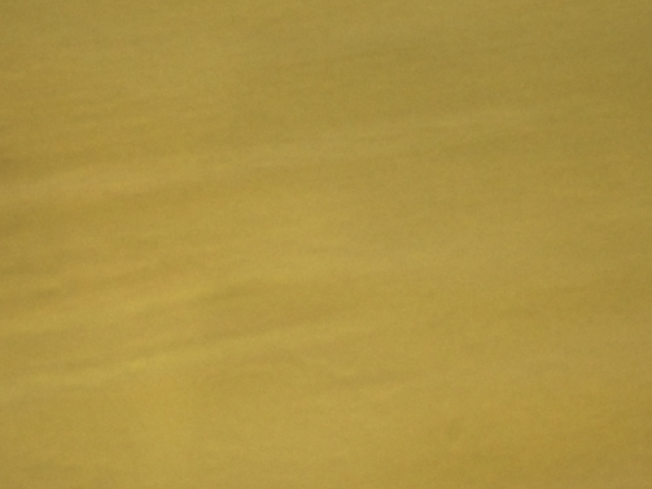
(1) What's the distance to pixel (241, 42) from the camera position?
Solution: 303 millimetres.
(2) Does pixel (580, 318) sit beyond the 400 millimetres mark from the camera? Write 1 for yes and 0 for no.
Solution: 0
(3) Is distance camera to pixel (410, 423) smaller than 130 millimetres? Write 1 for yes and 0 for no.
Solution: 0
